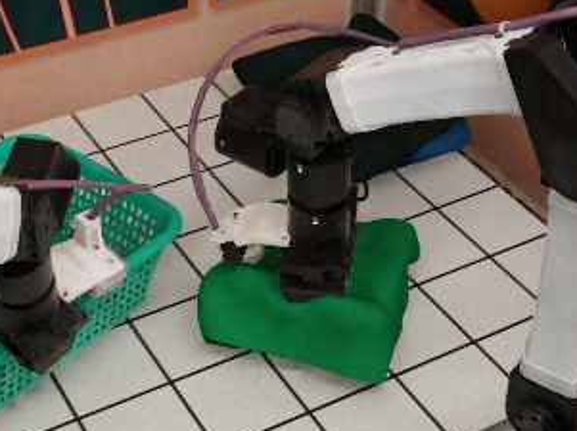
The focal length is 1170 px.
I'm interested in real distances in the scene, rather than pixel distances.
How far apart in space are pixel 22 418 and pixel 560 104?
0.607m

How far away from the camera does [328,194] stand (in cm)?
103.2

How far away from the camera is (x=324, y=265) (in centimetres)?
107.0

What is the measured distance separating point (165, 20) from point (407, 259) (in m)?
0.497

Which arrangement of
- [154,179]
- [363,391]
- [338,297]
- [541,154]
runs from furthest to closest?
[154,179] → [363,391] → [338,297] → [541,154]

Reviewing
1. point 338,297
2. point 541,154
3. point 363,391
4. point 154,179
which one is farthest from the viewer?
point 154,179

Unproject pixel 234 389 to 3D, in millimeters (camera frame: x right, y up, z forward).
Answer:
(-53, -172, 1159)

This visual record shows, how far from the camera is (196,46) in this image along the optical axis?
1.585 metres

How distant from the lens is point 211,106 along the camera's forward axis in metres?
1.558

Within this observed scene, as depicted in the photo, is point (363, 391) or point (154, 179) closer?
point (363, 391)

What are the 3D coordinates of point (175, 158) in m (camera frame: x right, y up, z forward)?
(-0.142, 0.072, 1.464)

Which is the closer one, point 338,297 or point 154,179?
point 338,297

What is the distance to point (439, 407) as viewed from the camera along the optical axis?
115.0cm

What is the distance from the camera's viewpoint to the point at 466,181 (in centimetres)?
144.1

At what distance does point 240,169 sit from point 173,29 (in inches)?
9.24

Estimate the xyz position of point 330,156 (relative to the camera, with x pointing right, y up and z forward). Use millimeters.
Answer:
(36, 52, 1017)

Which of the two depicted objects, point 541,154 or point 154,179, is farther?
point 154,179

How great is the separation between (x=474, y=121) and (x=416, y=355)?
0.460m

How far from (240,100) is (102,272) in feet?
0.646

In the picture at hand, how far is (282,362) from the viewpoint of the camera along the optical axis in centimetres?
119.0

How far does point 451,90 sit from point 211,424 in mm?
426

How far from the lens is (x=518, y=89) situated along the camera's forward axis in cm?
82.0

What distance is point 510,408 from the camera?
1.003 m
